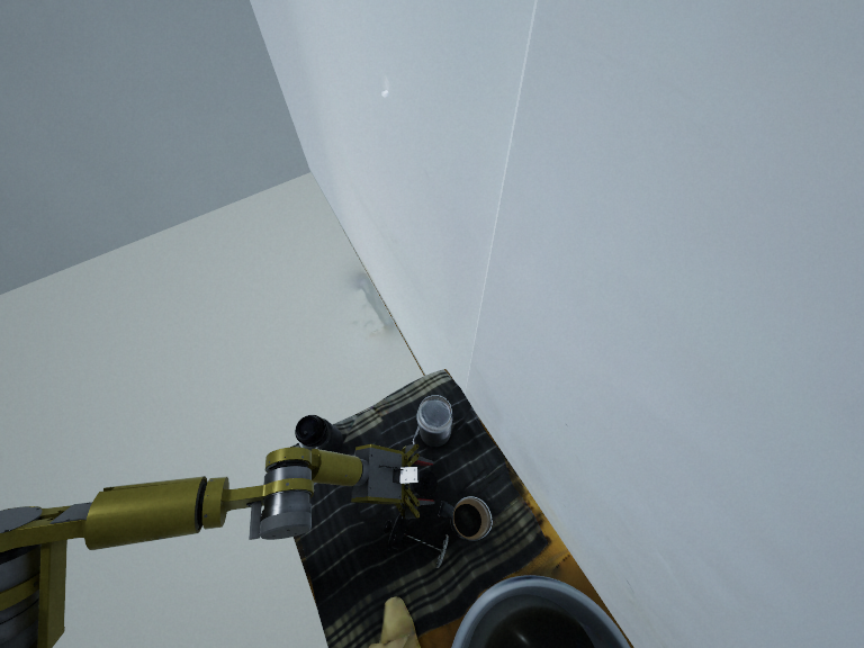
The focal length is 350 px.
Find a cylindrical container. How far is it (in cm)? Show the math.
Pixel: (430, 417)
Endpoints: (417, 418), (452, 423)
Apparent span = sqrt((452 - 417)^2 + (423 - 418)^2) = 35 px
True span: about 7.5 cm
Distance from the camera = focal length * true span / apparent span = 350 * 7.5 / 35 = 75.0 cm
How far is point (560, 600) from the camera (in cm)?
64.3
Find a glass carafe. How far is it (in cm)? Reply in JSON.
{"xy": [471, 513], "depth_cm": 77.0}
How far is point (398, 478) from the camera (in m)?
0.66
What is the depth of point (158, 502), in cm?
41.3
